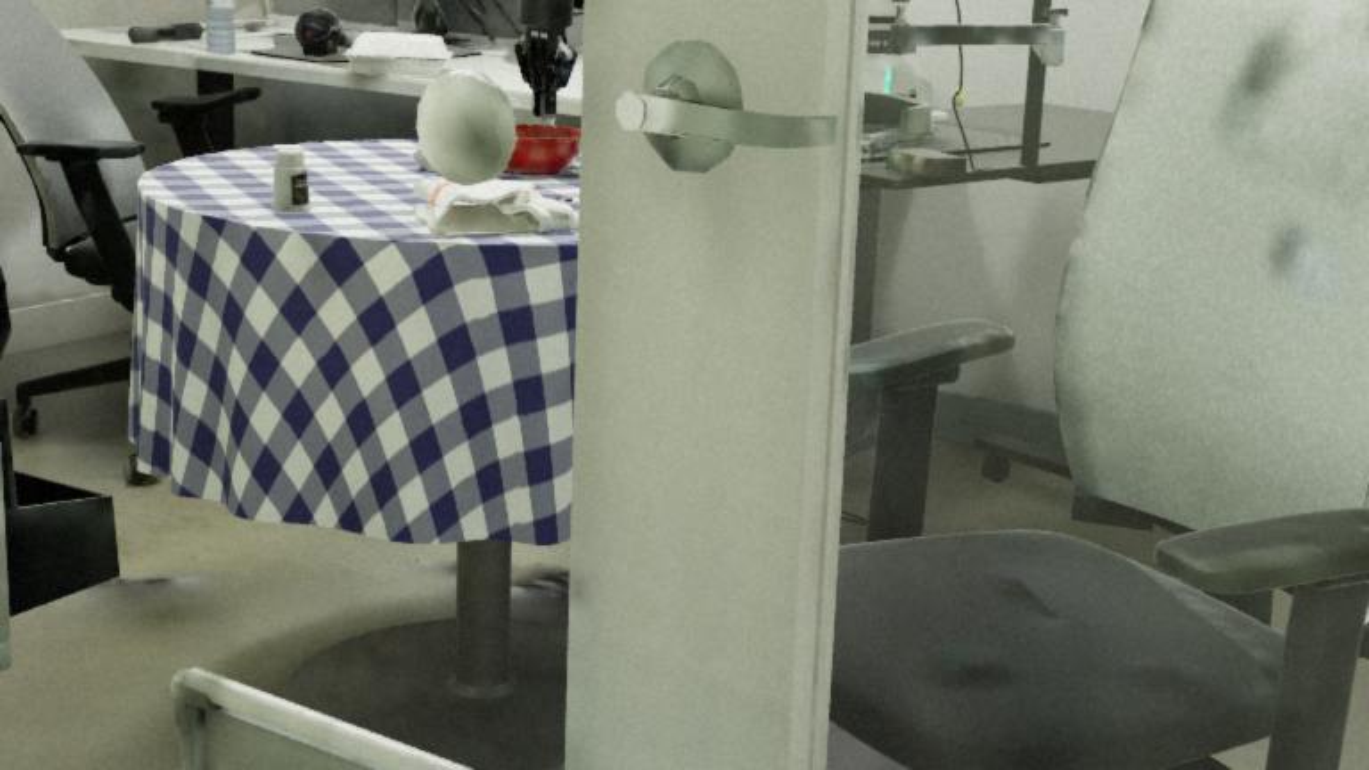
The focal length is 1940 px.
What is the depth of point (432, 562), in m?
3.303
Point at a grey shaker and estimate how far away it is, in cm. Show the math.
Pixel: (291, 184)
Edge pixels: (292, 149), (292, 212)
Size in pixels = 212 − 149 = 63 px
Actual size ≈ 7.4 cm
Depth = focal length × actual size ÷ size in pixels = 1940 × 7.4 ÷ 63 = 227.9 cm
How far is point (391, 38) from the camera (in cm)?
383.8
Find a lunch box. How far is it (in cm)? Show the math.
Pixel: (405, 52)
Edge pixels: (342, 53), (452, 53)
Size in pixels = 452 − 342 = 110 px
Actual size ≈ 23.0 cm
Depth = focal length × actual size ÷ size in pixels = 1940 × 23.0 ÷ 110 = 405.6 cm
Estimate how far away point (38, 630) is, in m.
2.944
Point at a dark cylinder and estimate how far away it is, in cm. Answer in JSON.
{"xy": [172, 31], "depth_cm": 429.2}
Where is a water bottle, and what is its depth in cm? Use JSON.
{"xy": [220, 32], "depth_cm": 409.7}
